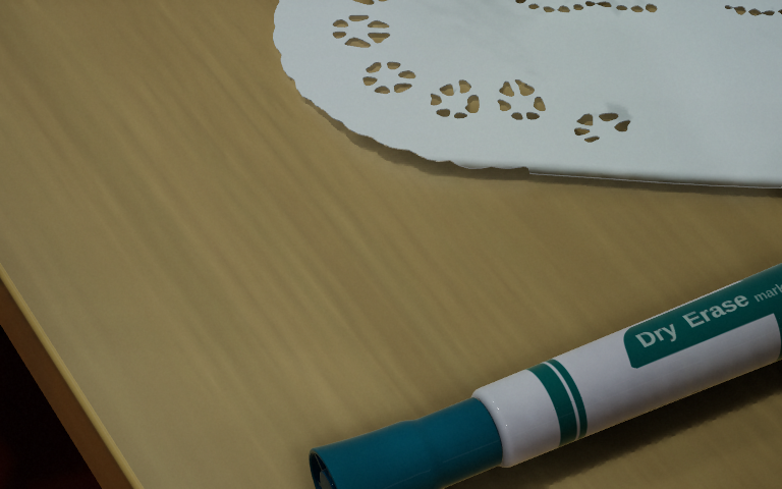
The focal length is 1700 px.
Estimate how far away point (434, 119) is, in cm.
39.8
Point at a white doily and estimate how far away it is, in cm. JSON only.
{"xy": [726, 60], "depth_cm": 41.5}
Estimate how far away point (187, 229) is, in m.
0.378
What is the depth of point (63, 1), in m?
0.423
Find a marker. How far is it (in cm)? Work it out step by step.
Position in the image: (543, 410)
Edge pixels: (625, 328), (658, 407)
Apparent size = sqrt((658 - 625)^2 + (407 - 328)^2) = 86 px
Real size ≈ 1.7 cm
Distance = focal length * real size / apparent size = 1700 * 1.7 / 86 = 33.6 cm
